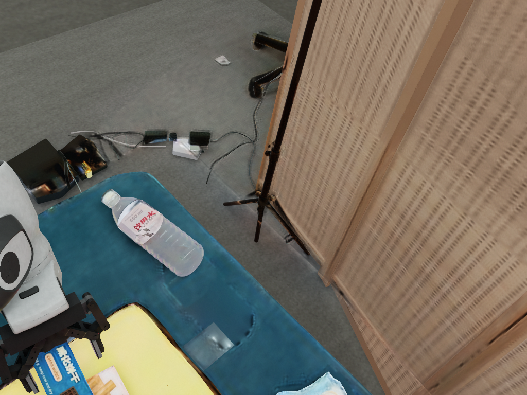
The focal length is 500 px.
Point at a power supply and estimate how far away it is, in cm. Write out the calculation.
Position in the image: (149, 139)
Edge pixels: (144, 137), (166, 136)
Size in pixels = sqrt((166 - 144)**2 + (137 - 136)**2) = 22 px
True size ~ 9.4 cm
Depth = focal length * true size / size in pixels = 500 * 9.4 / 22 = 213.6 cm
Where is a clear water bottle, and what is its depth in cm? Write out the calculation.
Position in the image: (179, 251)
Edge pixels: (111, 198), (197, 266)
Size in pixels = sqrt((197 - 111)**2 + (266 - 198)**2) = 110 px
True size ~ 22.0 cm
Depth = focal length * true size / size in pixels = 500 * 22.0 / 110 = 100.0 cm
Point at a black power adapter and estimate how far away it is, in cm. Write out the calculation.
Position in the image: (205, 138)
Edge pixels: (189, 140), (209, 141)
Size in pixels = sqrt((209 - 189)**2 + (141 - 140)**2) = 20 px
True size ~ 8.6 cm
Depth = focal length * true size / size in pixels = 500 * 8.6 / 20 = 215.0 cm
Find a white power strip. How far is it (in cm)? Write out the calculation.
Position in the image: (181, 149)
Edge pixels: (172, 145), (204, 152)
Size in pixels = sqrt((204 - 172)**2 + (152 - 145)**2) = 33 px
True size ~ 13.5 cm
Depth = focal length * true size / size in pixels = 500 * 13.5 / 33 = 204.5 cm
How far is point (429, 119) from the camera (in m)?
1.155
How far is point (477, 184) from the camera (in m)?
1.050
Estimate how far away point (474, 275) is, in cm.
111.1
